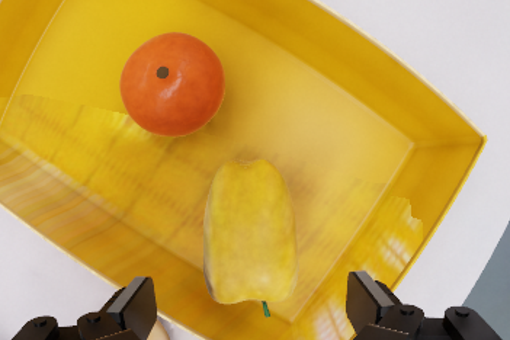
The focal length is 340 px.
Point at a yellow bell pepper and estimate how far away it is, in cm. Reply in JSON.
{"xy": [252, 237], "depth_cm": 21.0}
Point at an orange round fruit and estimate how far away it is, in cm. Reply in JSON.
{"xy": [193, 77], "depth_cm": 19.1}
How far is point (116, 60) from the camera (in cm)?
24.9
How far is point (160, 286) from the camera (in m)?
0.251
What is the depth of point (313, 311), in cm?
28.2
